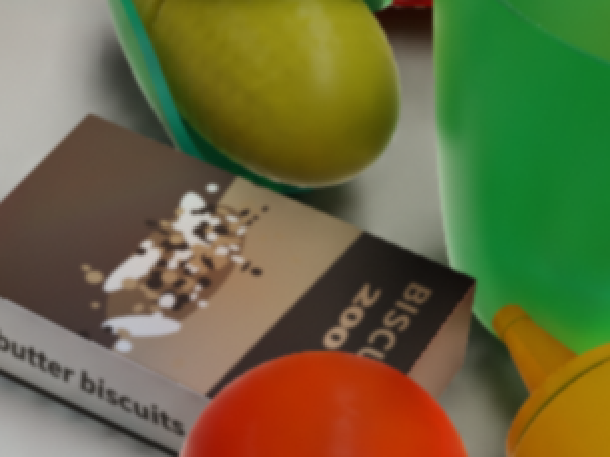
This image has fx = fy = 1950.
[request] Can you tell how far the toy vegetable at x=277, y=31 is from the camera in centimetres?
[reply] 32.7 centimeters.
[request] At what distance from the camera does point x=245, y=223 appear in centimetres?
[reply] 32.4 centimeters.
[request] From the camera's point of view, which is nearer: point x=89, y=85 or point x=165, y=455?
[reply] Point x=165, y=455.
